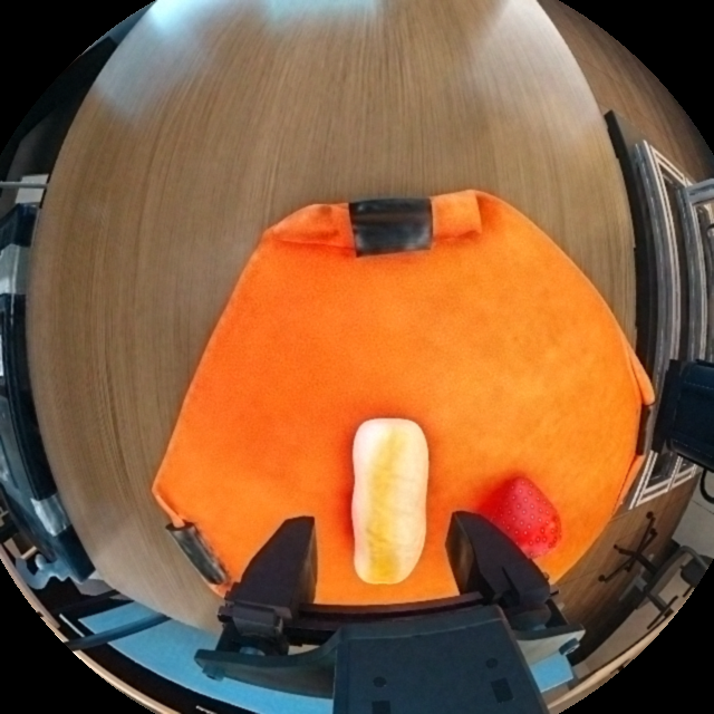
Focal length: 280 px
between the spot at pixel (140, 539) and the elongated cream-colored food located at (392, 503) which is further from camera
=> spot at pixel (140, 539)
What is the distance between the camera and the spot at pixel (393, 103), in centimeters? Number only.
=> 10.3
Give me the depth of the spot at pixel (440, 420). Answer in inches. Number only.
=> 4.7
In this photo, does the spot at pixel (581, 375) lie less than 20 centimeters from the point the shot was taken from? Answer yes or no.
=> Yes.
